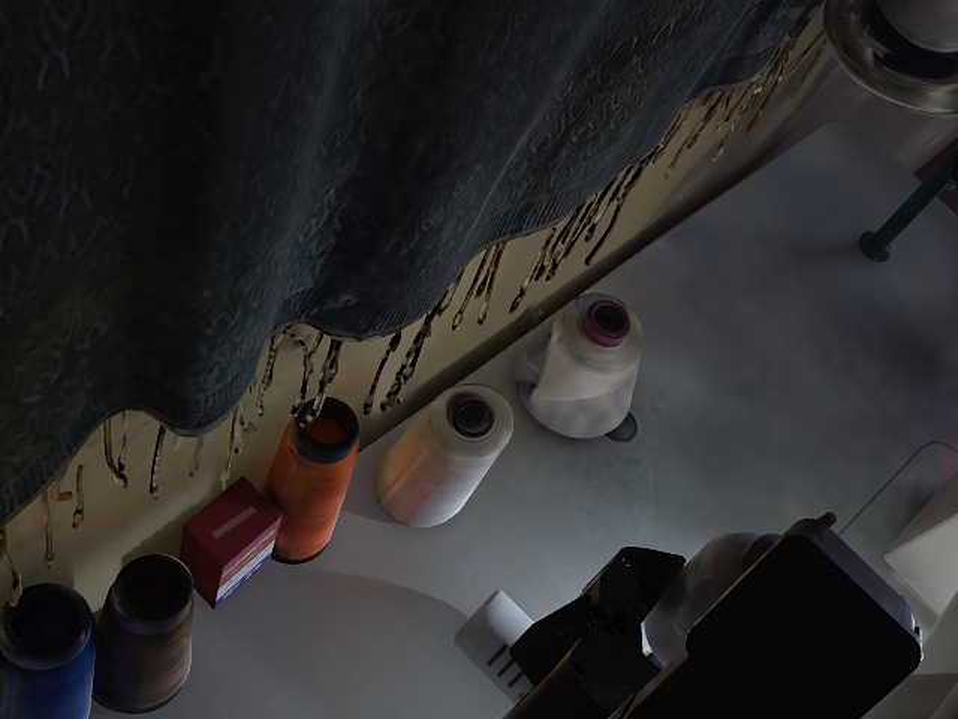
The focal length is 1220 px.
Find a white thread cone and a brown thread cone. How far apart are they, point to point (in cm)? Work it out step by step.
White thread cone: at (451, 466), depth: about 64.9 cm
Brown thread cone: at (132, 608), depth: about 52.3 cm
Offset in the image plane: about 14.2 cm
Depth offset = 64.9 - 52.3 = 12.6 cm
Straight-line distance = sqrt(offset in the image plane^2 + depth offset^2) = sqrt(14.2^2 + 12.6^2) = 19.0 cm
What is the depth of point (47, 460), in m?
0.387
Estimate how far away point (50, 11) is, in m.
0.239
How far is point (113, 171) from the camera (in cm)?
30.1
